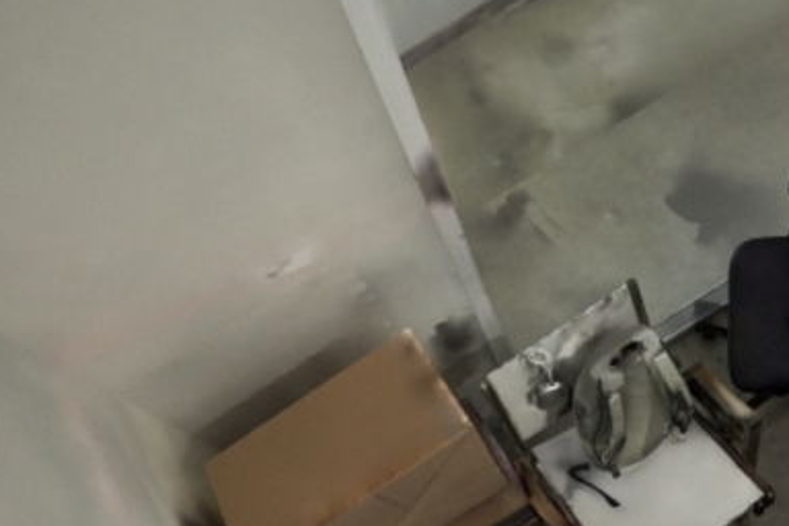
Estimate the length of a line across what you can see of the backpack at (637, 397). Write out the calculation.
Physical size ~ 33.0 cm
Endpoints: (584, 449), (679, 357)
Size in pixels = sqrt((679 - 584)**2 + (449 - 357)**2) = 132 px
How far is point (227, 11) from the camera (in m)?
0.970
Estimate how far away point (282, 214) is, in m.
1.321
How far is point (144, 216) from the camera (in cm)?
118.8
